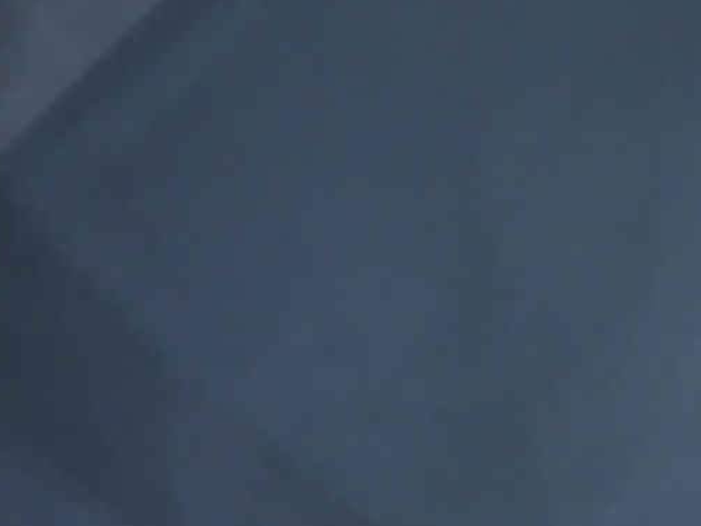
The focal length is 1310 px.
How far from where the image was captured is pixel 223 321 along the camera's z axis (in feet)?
0.300

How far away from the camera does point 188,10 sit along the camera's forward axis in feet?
0.283

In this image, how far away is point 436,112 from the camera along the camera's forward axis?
89 millimetres

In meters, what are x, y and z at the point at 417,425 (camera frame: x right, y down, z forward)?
(0.005, 0.012, 0.094)

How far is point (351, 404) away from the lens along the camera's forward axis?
0.093 meters

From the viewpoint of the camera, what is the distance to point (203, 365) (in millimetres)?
92

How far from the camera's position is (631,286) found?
0.300 feet

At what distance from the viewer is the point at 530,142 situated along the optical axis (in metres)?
0.089

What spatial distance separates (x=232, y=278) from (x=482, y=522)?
2.6cm

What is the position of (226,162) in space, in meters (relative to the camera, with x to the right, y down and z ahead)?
(-0.008, -0.007, 0.089)

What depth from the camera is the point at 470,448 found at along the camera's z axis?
0.308 feet

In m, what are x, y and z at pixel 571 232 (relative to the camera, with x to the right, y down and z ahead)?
(0.015, -0.002, 0.091)

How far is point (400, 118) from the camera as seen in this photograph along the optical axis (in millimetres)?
89

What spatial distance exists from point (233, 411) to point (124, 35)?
0.027 m
